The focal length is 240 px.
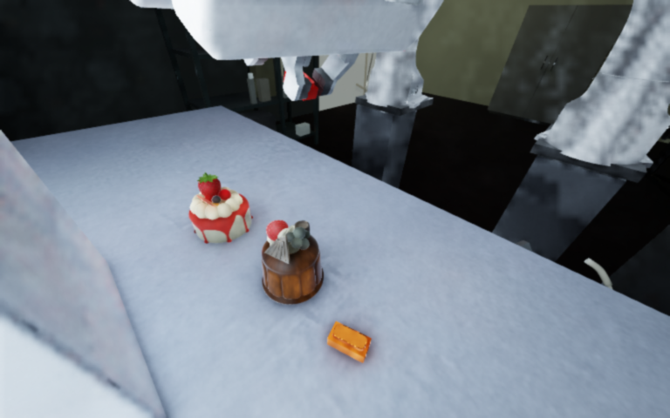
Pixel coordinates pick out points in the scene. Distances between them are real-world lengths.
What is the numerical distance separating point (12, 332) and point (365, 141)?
0.817 m

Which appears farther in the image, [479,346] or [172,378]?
[479,346]

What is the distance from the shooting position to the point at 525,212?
0.577 m

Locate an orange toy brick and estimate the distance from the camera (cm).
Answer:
[351, 344], 18.5 cm

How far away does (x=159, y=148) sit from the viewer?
1.550 ft

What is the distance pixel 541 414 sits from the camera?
0.545 feet

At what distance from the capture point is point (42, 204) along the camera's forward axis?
160 millimetres

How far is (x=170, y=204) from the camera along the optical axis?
0.335 meters

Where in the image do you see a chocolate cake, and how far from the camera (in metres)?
(283, 260), 0.200 metres

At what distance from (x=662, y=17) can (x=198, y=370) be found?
729 millimetres

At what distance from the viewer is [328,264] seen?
26.2cm

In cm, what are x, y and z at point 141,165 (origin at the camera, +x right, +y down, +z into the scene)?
(-32.9, -7.4, 41.6)

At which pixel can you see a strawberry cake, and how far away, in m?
(208, 218), 0.263 m

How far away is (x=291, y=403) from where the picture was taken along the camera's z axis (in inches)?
6.53

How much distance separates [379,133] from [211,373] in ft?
2.398

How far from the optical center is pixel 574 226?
0.523m

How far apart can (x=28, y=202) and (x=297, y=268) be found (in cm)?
16.6

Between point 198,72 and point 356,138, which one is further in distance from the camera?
point 198,72

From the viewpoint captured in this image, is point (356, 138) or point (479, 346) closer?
point (479, 346)

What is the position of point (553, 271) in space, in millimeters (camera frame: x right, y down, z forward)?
(239, 68, 267)
